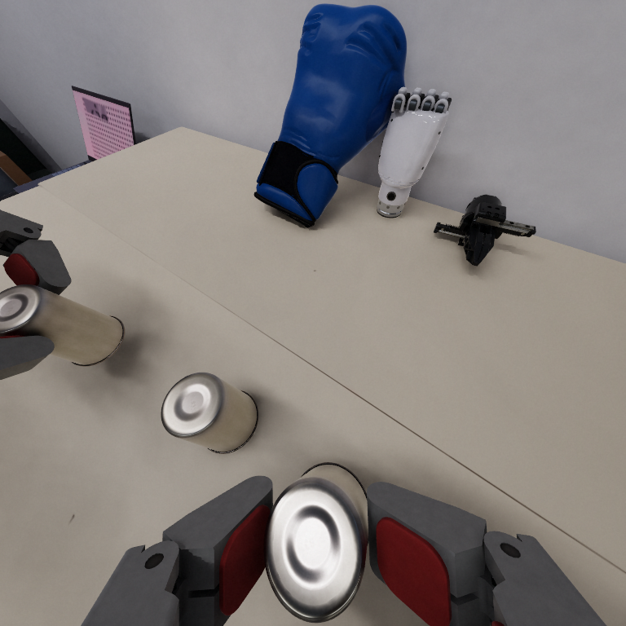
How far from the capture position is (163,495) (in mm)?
202

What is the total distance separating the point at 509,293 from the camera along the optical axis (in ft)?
1.042

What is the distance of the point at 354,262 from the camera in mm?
358

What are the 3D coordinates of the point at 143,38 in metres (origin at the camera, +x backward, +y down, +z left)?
(-0.582, -0.710, 0.438)

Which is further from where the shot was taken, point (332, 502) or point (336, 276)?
point (336, 276)

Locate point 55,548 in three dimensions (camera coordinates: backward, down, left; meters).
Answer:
(-0.184, 0.194, 0.212)

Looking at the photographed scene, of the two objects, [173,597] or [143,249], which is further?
[143,249]

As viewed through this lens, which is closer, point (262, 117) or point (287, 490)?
point (287, 490)

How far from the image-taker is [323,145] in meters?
0.339

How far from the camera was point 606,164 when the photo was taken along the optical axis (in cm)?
29.8

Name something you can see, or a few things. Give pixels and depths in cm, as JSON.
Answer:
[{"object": "white robot hand model", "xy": [409, 134], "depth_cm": 32.5}, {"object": "silver cup", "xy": [304, 557], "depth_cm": 9.8}, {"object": "blue boxing glove", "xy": [349, 67], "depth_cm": 30.3}]

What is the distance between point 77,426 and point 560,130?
686 mm

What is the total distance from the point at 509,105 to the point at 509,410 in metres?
0.403

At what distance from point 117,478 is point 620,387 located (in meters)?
0.523

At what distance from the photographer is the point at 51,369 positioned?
270 mm

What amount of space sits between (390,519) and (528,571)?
47 mm

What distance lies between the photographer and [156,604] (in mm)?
71

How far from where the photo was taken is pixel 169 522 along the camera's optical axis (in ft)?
0.630
